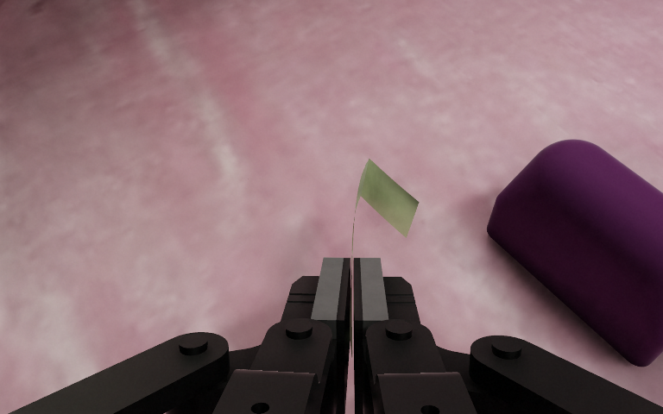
The purple block, relative to the gripper: left side or right side?
=> right
How far ahead, along the approach direction, is the purple block from the gripper fingers?
=> 0.018 meters
